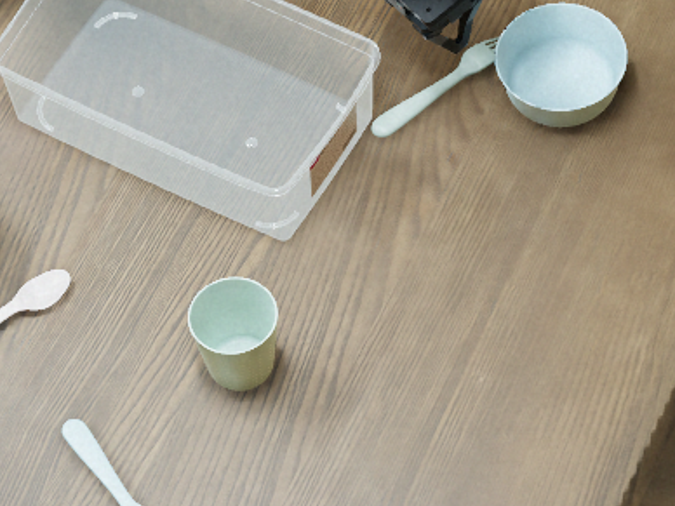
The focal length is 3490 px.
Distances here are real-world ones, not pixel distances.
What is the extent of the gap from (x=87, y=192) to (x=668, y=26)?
55.2 cm

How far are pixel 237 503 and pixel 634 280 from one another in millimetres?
402

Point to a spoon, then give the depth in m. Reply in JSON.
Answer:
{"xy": [47, 286], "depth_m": 3.082}

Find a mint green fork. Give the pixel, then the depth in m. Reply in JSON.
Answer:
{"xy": [470, 65], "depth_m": 3.173}

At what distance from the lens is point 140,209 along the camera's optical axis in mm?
3124

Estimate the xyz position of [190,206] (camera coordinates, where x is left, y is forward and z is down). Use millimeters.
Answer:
(131, 3122, -42)

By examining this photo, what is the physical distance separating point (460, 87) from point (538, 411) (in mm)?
346

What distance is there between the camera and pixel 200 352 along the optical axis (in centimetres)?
297.1

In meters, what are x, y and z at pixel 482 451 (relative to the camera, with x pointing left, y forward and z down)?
(-0.124, 2.969, 0.169)

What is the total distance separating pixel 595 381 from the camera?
9.835ft

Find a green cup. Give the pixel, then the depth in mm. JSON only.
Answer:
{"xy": [240, 308], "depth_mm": 3010}

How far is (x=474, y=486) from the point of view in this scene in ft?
9.683

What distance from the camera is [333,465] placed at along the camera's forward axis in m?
2.971

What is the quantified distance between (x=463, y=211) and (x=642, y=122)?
18.5 centimetres

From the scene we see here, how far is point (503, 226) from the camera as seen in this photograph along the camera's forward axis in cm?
308.8

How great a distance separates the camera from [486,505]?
294.1cm

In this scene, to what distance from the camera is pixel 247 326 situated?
302.7cm

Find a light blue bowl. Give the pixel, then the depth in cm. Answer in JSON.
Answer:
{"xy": [548, 56], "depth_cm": 317.9}

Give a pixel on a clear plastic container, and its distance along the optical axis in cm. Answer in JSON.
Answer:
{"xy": [120, 40], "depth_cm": 322.1}
